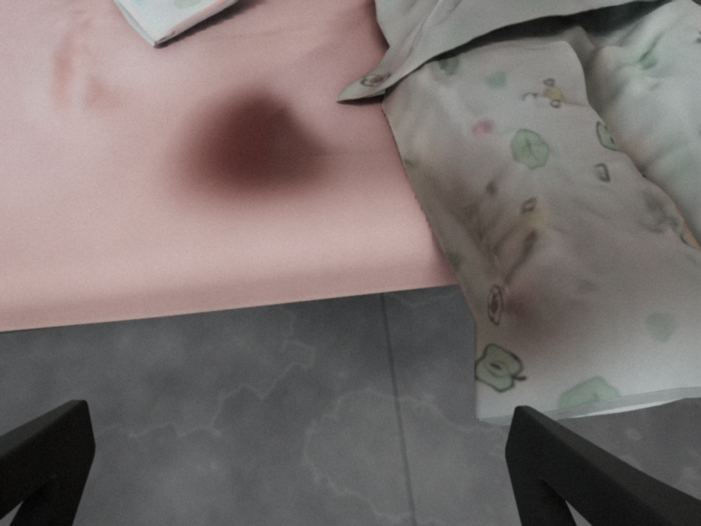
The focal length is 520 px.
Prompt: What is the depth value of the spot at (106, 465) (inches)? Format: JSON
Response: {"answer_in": 36.2}

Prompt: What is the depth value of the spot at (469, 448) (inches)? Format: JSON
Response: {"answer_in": 35.1}

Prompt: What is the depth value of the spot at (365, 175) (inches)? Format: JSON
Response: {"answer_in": 10.1}

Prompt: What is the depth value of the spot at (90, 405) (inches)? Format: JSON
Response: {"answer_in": 38.3}

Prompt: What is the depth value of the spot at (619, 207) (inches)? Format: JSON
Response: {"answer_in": 7.7}

